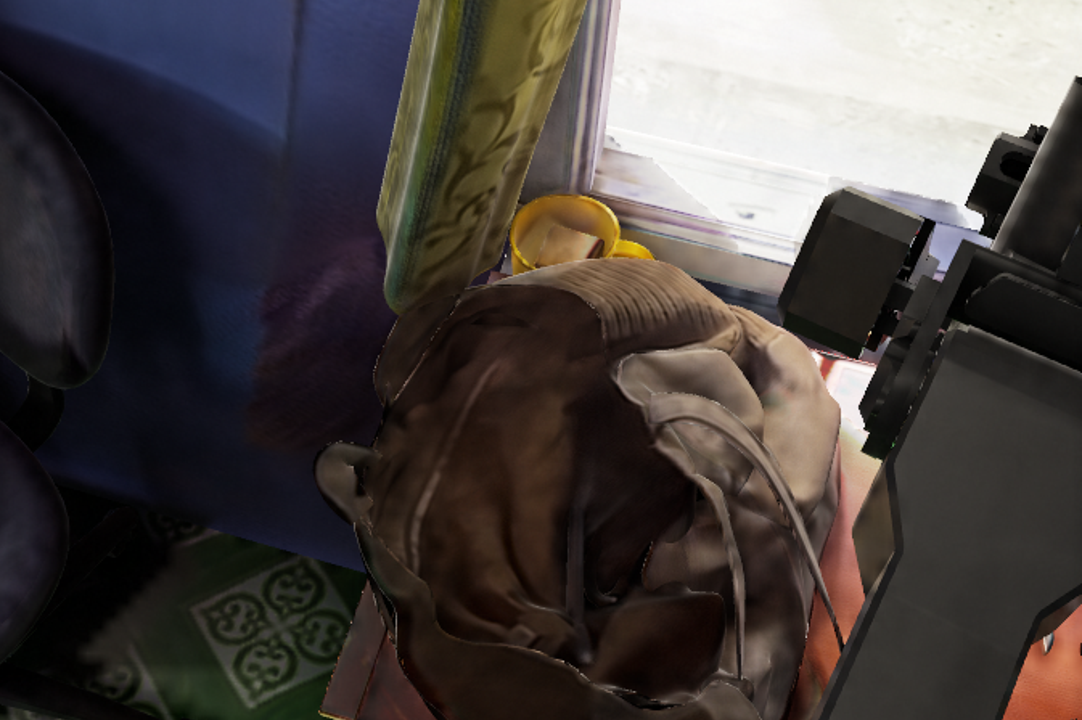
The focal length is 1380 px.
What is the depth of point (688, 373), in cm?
81.6
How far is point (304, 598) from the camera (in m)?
1.613
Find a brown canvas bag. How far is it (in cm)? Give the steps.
Location: (672, 579)
Edges: (379, 399), (807, 638)
Apparent span = √((807 − 379)² + (638 − 399)²) = 490 px
Actual span ≈ 28.8 cm
Distance = focal length × actual span / apparent span = 1380 × 28.8 / 490 = 81.1 cm
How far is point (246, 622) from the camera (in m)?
1.596
